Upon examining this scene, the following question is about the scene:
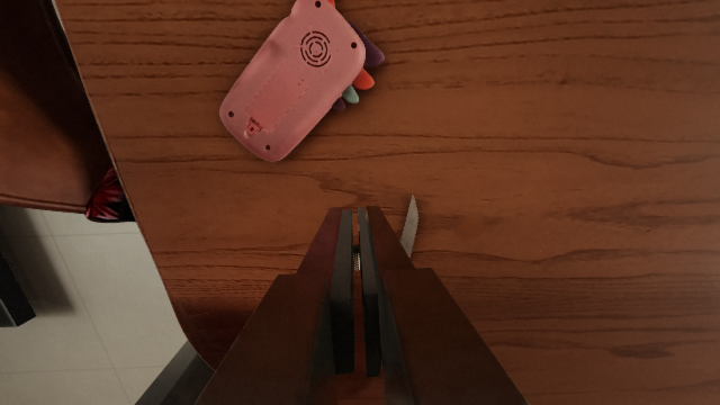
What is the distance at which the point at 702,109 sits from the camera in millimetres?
212

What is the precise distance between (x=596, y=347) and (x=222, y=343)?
487 millimetres

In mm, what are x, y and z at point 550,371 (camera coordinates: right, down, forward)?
(262, 232, 307)

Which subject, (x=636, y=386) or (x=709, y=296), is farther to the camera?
(x=636, y=386)

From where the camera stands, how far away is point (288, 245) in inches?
9.62

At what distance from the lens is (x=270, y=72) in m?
0.174

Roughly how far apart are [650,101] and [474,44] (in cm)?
17.9

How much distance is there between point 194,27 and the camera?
0.186 m

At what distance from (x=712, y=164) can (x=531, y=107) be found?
0.206 metres

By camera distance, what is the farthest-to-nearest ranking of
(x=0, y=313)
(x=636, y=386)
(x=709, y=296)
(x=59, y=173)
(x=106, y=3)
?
(x=0, y=313)
(x=636, y=386)
(x=709, y=296)
(x=59, y=173)
(x=106, y=3)

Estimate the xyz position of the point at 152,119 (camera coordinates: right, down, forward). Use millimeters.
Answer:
(-191, -76, 205)

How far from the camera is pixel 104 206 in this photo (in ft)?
0.785

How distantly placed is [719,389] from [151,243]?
0.784m

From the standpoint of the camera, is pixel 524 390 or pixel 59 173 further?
pixel 524 390

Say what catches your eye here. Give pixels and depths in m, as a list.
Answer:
- black handled knife [410,223]: 0.235 m
- pink battery cover [281,91]: 0.178 m
- pink toy phone [348,50]: 0.171 m

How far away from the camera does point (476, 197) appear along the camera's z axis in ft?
0.764

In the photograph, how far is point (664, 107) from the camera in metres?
0.211

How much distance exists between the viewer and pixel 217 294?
0.854 feet
